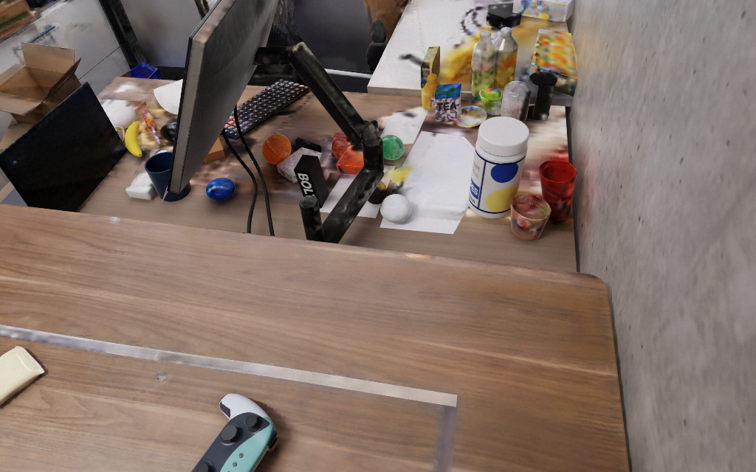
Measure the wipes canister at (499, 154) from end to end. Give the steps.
Real size ≈ 22.9 cm
Edge pixels: (487, 218), (507, 117)
Apparent size = √((507 − 487)² + (218 − 117)²) = 103 px
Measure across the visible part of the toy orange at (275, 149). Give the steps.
Real size ≈ 7.2 cm
Edge pixels: (262, 149), (290, 149)
Apparent size = 290 − 262 = 28 px
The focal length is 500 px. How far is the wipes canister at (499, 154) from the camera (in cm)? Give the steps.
Distance from the camera = focal length × real size / apparent size = 500 × 22.9 / 103 = 111.2 cm
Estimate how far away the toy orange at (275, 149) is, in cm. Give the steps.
Distance from the camera = focal length × real size / apparent size = 500 × 7.2 / 28 = 128.6 cm
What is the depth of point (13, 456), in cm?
68.0
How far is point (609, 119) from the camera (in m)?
0.970
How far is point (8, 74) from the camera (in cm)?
179.5
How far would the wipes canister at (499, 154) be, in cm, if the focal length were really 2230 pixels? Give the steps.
Distance from the camera = focal length × real size / apparent size = 2230 × 22.9 / 103 = 495.8 cm
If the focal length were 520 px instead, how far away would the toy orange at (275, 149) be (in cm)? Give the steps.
Distance from the camera = focal length × real size / apparent size = 520 × 7.2 / 28 = 133.7 cm
